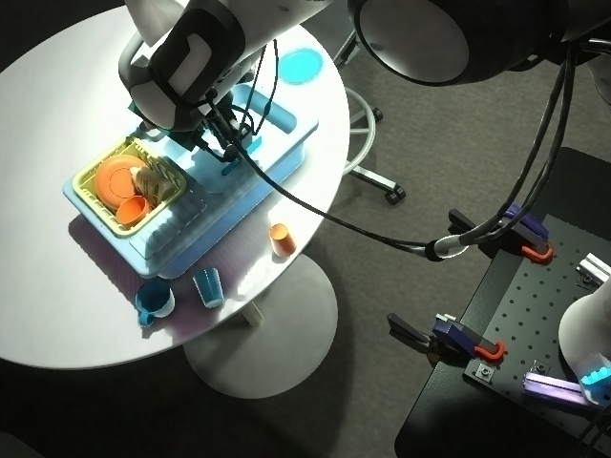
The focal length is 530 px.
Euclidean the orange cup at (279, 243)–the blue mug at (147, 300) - 23.8 cm
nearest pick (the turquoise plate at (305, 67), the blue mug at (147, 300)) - the blue mug
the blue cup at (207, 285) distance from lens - 83.6 cm
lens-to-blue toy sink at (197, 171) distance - 95.1 cm
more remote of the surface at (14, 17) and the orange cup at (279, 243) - the surface at (14, 17)
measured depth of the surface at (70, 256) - 95.7 cm
